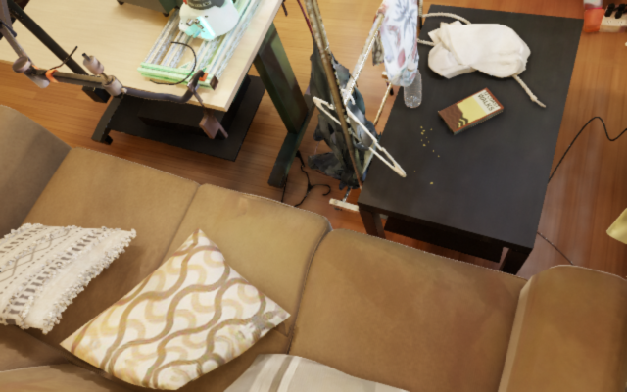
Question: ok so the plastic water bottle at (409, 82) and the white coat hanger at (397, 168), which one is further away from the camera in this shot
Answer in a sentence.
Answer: The plastic water bottle is further.

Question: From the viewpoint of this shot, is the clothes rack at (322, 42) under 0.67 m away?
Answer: no

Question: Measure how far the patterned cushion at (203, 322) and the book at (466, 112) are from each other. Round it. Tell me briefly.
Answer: ~1.1 m

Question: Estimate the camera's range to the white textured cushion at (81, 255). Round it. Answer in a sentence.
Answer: The depth is 1.5 m.

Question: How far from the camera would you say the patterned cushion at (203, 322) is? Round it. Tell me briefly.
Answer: Around 1.3 m.

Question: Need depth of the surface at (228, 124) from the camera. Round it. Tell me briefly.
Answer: Maybe 2.2 m.

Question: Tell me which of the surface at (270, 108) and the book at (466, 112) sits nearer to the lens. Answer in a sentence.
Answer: It's the book at (466, 112).

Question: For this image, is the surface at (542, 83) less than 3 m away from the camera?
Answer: yes

